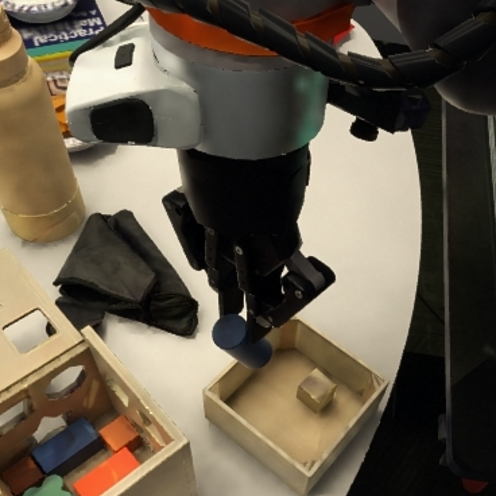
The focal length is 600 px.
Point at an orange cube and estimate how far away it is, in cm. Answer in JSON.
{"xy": [119, 429], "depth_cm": 58.0}
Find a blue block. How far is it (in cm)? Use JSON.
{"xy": [84, 438], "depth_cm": 57.1}
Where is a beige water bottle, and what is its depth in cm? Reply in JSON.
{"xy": [16, 116], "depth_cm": 59.0}
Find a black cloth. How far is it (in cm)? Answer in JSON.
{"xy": [105, 254], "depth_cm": 68.2}
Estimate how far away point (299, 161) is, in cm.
33.0
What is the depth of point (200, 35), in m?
0.253
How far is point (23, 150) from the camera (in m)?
0.621
